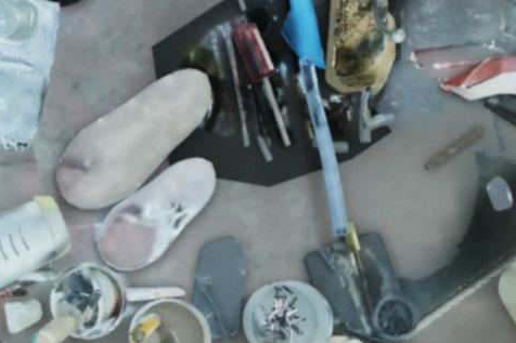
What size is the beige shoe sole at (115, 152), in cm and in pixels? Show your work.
True span ≈ 20.0 cm
Endpoints: (67, 201), (198, 70)
Span in pixels = sqrt((198 - 67)^2 + (201 - 70)^2) = 185 px
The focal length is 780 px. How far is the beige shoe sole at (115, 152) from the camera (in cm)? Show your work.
Distance = focal length * true span / span in pixels = 780 * 20.0 / 185 = 84.3 cm
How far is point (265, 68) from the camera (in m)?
0.862
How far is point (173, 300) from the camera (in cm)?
72.3
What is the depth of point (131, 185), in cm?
84.3
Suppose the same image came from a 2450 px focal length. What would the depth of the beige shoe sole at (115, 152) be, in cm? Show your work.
Distance = focal length * true span / span in pixels = 2450 * 20.0 / 185 = 264.9 cm
